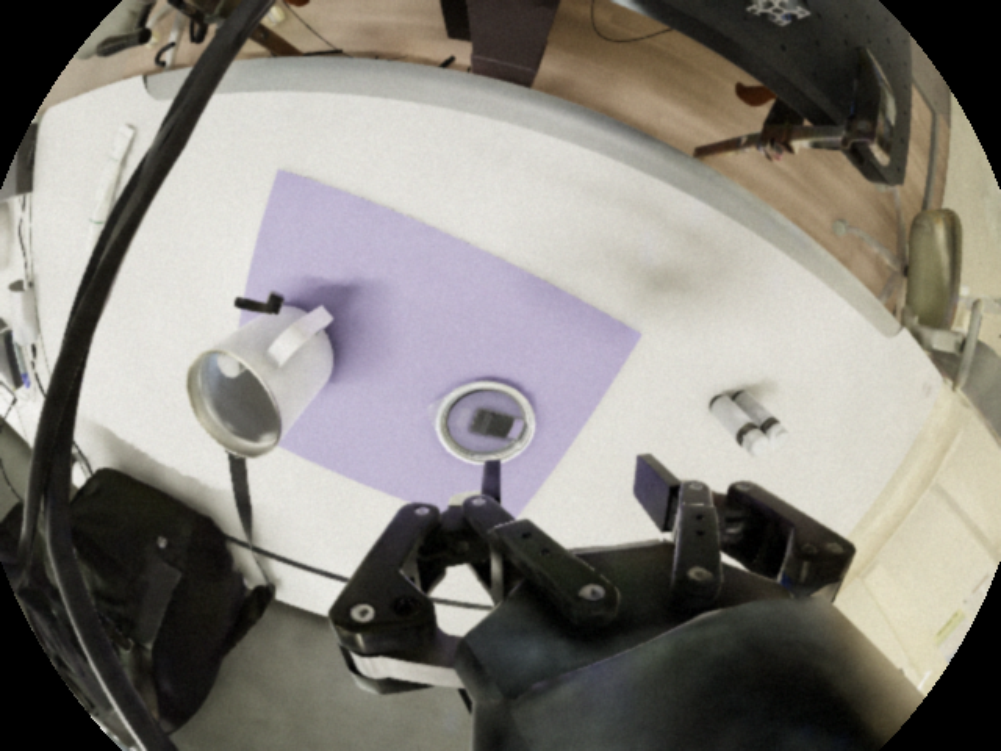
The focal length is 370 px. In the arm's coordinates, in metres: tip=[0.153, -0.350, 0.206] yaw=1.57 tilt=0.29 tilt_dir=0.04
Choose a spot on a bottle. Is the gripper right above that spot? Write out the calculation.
Bottle: at (739, 431)
Spot straight below the gripper: (535, 355)
Gap right in the image ≈ 0.178 m
Gap up in the image ≈ -0.052 m
Image right, in the arm's axes = (cos(yaw), sin(yaw)) = (cos(1.57), sin(1.57)) = (0.001, 1.000)
Image up, in the arm's axes = (-sin(yaw), cos(yaw)) = (-1.000, 0.001)
Move = gap right × image right + gap up × image up = 0.178 × (0.001, 1.000) + (-0.052) × (-1.000, 0.001) = (0.052, 0.178) m
New position = tip + move = (0.153, -0.350) + (0.052, 0.178) = (0.205, -0.172) m
Length of the move = √(0.052² + 0.178²) = 0.185 m
Lined up (within 0.02 m)? 0.185 ≥ 0.02, so no
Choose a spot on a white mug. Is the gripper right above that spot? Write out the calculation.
White mug: at (233, 404)
Spot straight below the gripper: (535, 355)
Gap right in the image ≈ -0.245 m
Gap up in the image ≈ -0.007 m
Image right, in the arm's axes = (cos(yaw), sin(yaw)) = (cos(1.57), sin(1.57)) = (0.001, 1.000)
Image up, in the arm's axes = (-sin(yaw), cos(yaw)) = (-1.000, 0.001)
Move = gap right × image right + gap up × image up = -0.245 × (0.001, 1.000) + (-0.007) × (-1.000, 0.001) = (0.007, -0.245) m
New position = tip + move = (0.153, -0.350) + (0.007, -0.245) = (0.160, -0.595) m
Length of the move = √(0.007² + (-0.245)²) = 0.245 m
Lined up (within 0.02 m)? 0.245 ≥ 0.02, so no
